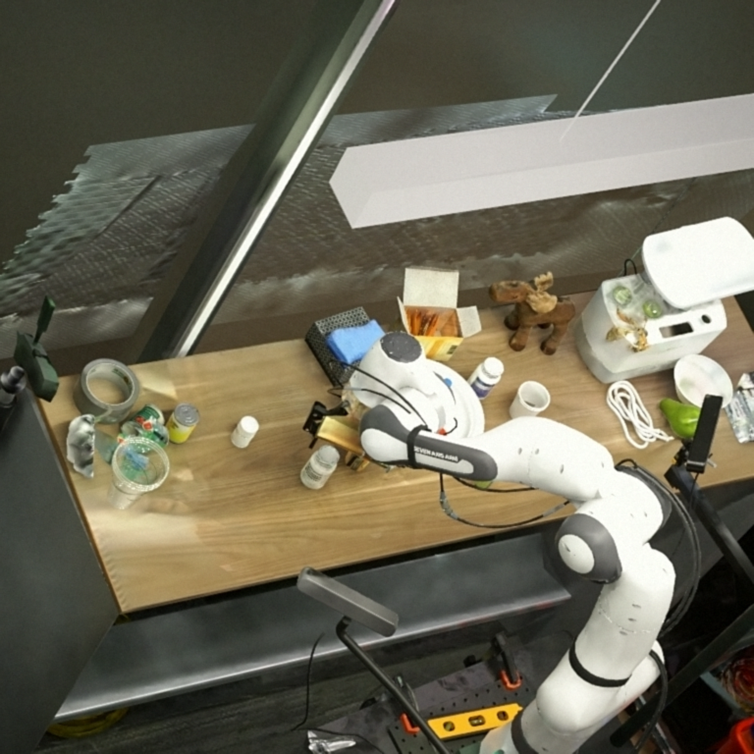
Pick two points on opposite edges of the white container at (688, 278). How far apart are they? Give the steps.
Physical span ~ 39.5 cm
Edges: (594, 374), (742, 225)
Apparent span = sqrt((742 - 594)**2 + (374 - 225)**2) = 210 px
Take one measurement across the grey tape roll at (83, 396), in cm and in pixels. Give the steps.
Physical span ~ 10.4 cm
Edges: (79, 376), (132, 406)
Apparent span = sqrt((132 - 79)**2 + (406 - 376)**2) = 61 px
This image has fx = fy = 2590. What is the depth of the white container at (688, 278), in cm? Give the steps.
Distance = focal length * physical span / apparent span = 2590 * 39.5 / 210 = 487.2 cm
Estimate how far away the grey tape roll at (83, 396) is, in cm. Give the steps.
Distance = focal length * physical span / apparent span = 2590 * 10.4 / 61 = 441.6 cm
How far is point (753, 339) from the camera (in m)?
5.138
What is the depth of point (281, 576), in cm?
442.4
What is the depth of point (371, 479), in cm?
460.5
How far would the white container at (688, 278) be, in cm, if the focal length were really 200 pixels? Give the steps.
Distance = focal length * physical span / apparent span = 200 * 39.5 / 210 = 37.6 cm
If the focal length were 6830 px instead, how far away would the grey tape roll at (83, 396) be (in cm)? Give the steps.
Distance = focal length * physical span / apparent span = 6830 * 10.4 / 61 = 1164.5 cm
